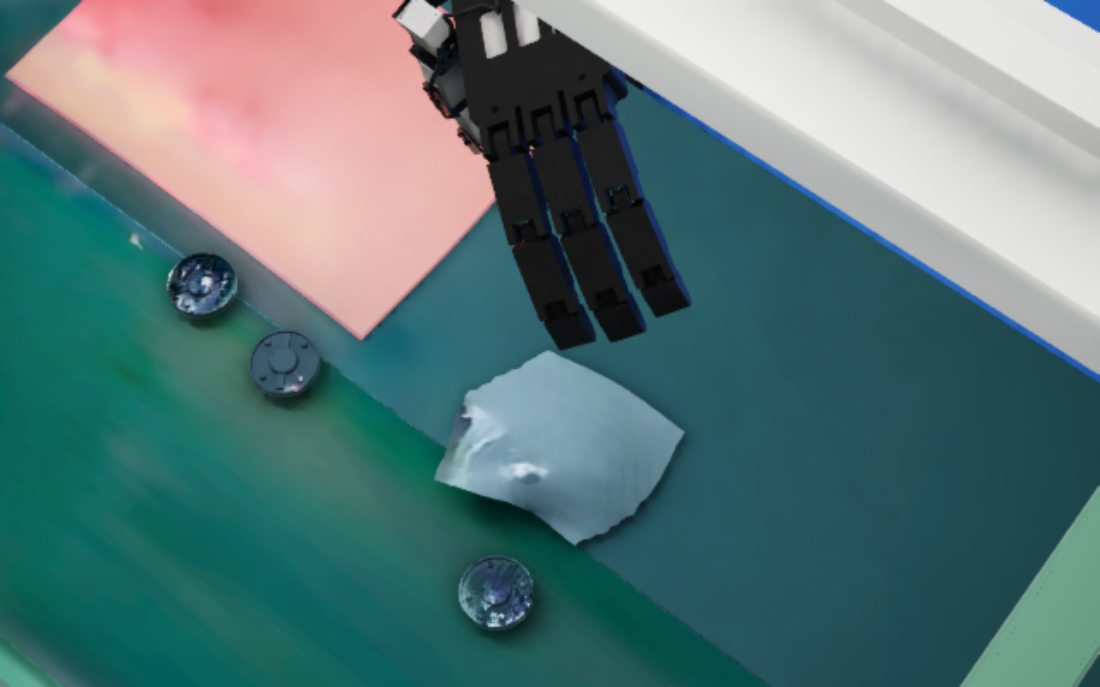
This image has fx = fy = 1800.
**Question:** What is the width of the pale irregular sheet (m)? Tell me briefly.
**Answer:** The pale irregular sheet is roughly 0.20 m across.

